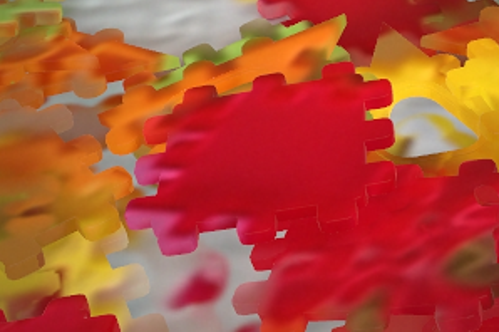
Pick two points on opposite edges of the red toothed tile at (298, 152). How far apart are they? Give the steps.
Real size ≈ 5.3 cm
Edges: (135, 176), (395, 138)
Size in the image = √((395 - 135)² + (176 - 138)²) = 263 px
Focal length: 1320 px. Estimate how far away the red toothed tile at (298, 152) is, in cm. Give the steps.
Distance = focal length × real size / size in the image = 1320 × 5.3 / 263 = 26.6 cm
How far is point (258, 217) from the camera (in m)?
0.247
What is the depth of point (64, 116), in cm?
29.2
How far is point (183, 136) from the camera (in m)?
0.274
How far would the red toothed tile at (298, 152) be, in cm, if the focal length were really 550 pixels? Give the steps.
Distance = focal length × real size / size in the image = 550 × 5.3 / 263 = 11.1 cm
